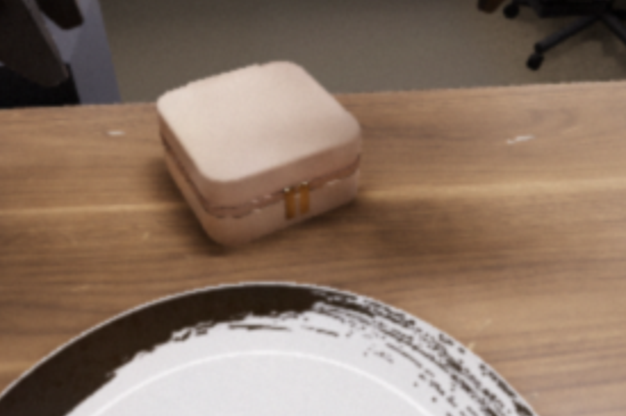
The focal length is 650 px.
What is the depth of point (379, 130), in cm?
44.6
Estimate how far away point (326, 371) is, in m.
0.30
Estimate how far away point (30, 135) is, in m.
0.44
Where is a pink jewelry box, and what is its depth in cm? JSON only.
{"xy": [265, 173], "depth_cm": 34.0}
